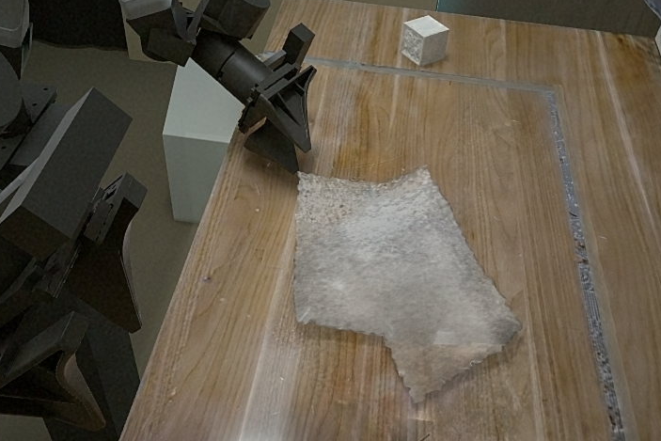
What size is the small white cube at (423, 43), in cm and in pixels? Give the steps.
Physical size: about 8.8 cm
Endpoints: (420, 66), (428, 15)
Apparent size = sqrt((428 - 420)^2 + (66 - 15)^2) = 52 px
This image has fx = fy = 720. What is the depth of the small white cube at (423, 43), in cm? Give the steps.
Distance = focal length * physical size / apparent size = 720 * 8.8 / 52 = 121.8 cm
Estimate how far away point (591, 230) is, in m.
0.911
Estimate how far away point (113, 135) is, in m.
0.364
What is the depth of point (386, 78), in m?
1.129
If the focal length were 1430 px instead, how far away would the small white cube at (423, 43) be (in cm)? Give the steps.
Distance = focal length * physical size / apparent size = 1430 * 8.8 / 52 = 242.0 cm
